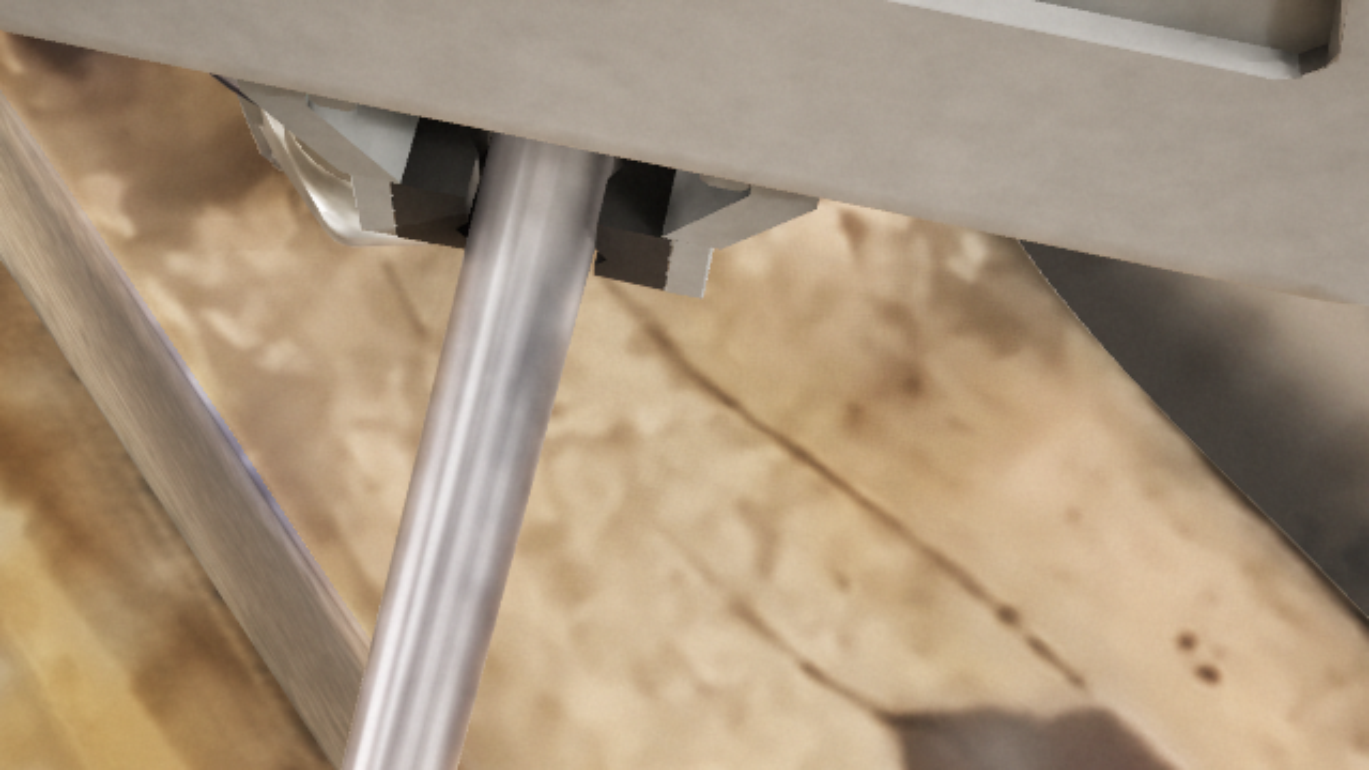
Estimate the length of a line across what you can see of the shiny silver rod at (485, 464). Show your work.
True size: about 1.4 cm
Edge pixels: (417, 448), (534, 476)
Apparent size = sqrt((534 - 417)^2 + (476 - 448)^2) = 120 px
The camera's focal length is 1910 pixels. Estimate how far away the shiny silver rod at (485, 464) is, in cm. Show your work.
Depth = focal length * true size / apparent size = 1910 * 1.4 / 120 = 22.3 cm
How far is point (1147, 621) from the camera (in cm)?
38.8
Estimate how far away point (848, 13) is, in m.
0.170
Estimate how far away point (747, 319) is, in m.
0.413
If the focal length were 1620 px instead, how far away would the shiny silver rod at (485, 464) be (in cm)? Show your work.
Depth = focal length * true size / apparent size = 1620 * 1.4 / 120 = 18.9 cm
